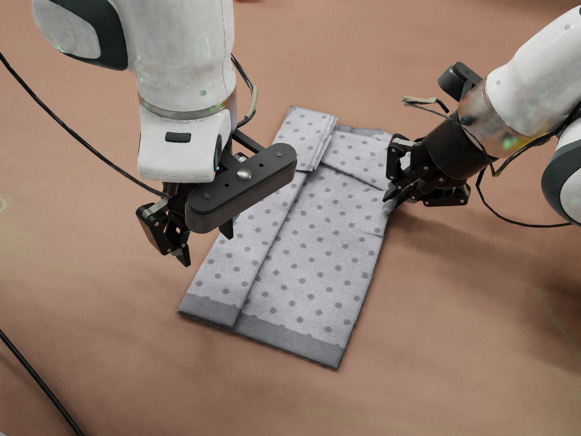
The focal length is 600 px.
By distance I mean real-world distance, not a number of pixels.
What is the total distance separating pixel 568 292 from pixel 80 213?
2.171 ft

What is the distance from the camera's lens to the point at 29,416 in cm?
65.9

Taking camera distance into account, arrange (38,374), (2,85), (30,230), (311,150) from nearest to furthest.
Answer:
(38,374), (30,230), (311,150), (2,85)

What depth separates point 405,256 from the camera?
2.629ft

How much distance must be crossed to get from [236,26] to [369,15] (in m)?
0.262

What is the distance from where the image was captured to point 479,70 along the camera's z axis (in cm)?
107.2

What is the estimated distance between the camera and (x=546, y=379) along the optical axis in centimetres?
68.7

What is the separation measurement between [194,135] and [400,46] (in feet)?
2.356

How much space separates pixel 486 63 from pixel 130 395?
0.825 m

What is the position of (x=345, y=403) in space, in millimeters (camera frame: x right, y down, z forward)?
(61, 206, 668)

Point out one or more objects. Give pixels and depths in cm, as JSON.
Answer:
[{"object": "cables", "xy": [13, 351], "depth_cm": 67.7}]

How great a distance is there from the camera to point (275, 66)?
1.080m

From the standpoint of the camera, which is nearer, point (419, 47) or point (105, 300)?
point (105, 300)

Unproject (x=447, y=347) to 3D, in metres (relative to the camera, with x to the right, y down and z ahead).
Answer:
(0.186, 0.153, 0.713)

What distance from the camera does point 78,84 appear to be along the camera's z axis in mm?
1045

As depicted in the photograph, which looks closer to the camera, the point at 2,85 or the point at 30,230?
the point at 30,230

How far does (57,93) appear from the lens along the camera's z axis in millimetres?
1029

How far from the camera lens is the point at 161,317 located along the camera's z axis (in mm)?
738
